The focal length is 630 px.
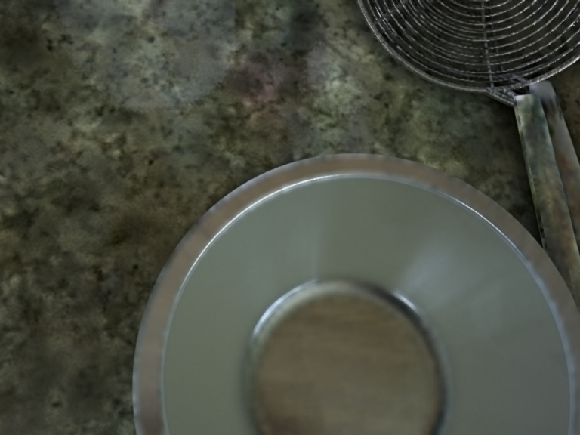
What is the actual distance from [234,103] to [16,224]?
97mm

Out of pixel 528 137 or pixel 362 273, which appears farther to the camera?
pixel 528 137

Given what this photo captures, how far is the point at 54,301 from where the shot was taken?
232 mm

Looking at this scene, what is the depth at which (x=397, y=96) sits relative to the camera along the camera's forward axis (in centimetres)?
27.9

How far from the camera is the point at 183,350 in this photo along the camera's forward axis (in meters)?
0.195

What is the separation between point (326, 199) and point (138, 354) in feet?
0.260

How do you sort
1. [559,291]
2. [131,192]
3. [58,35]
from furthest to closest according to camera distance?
[58,35]
[131,192]
[559,291]

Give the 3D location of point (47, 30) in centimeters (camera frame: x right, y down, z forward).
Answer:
(-10.1, -7.8, 26.9)

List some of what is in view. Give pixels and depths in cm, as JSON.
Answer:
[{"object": "silver utensil", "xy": [538, 150], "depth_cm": 25.9}]

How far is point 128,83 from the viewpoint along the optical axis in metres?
0.265

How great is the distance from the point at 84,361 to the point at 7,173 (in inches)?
3.10

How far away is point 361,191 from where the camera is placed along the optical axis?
21.6 cm

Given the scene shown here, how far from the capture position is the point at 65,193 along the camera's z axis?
24.6 cm

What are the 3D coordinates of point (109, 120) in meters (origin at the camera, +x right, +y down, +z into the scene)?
(-0.072, -0.039, 0.259)

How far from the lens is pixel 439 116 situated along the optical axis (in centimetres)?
27.8

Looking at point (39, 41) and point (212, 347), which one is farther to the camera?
point (39, 41)

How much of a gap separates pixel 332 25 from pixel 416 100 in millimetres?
52

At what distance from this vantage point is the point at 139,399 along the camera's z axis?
17.7 cm
